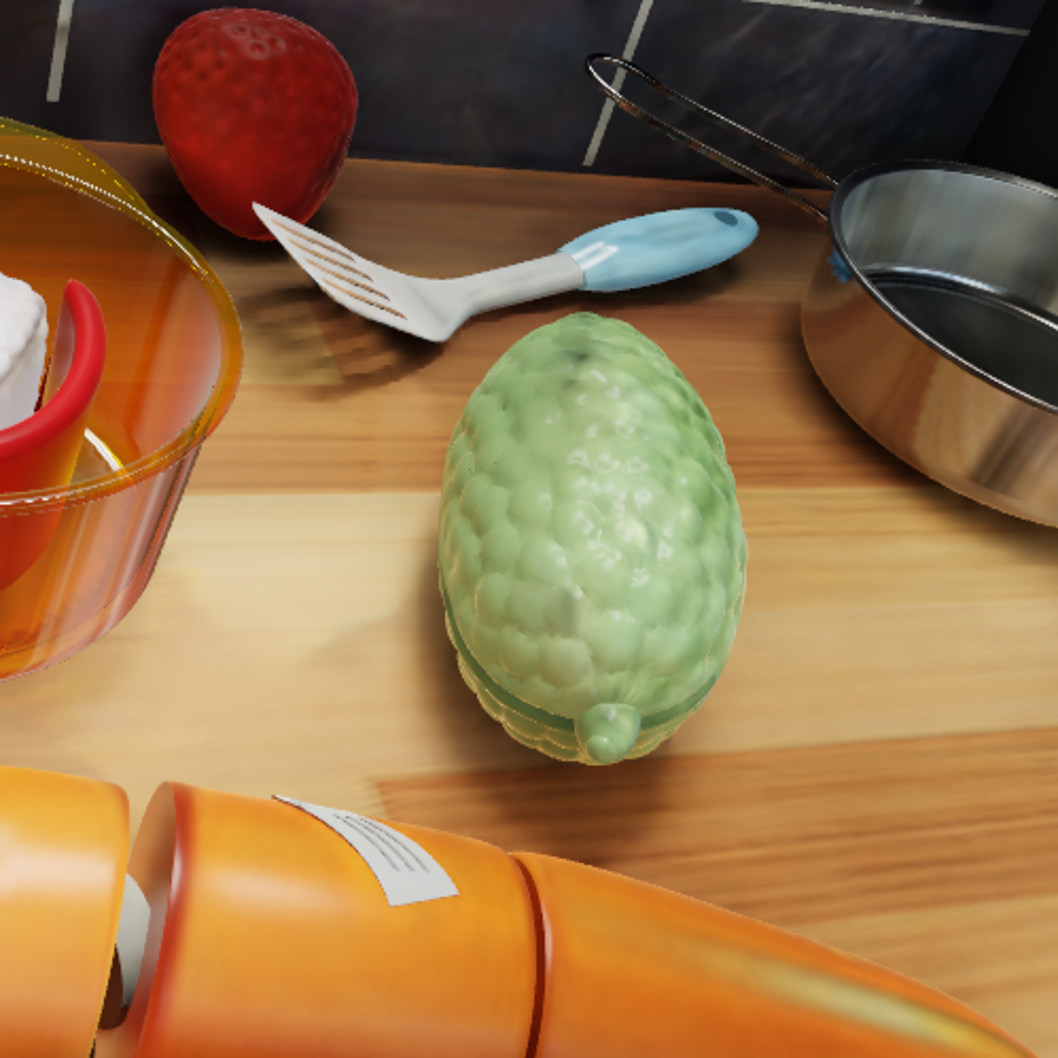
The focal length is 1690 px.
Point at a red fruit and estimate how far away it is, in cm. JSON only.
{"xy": [263, 100], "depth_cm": 31.1}
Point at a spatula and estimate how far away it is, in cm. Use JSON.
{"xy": [446, 302], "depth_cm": 32.7}
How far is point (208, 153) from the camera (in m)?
0.317
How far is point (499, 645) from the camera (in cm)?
22.6
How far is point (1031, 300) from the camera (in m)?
0.385
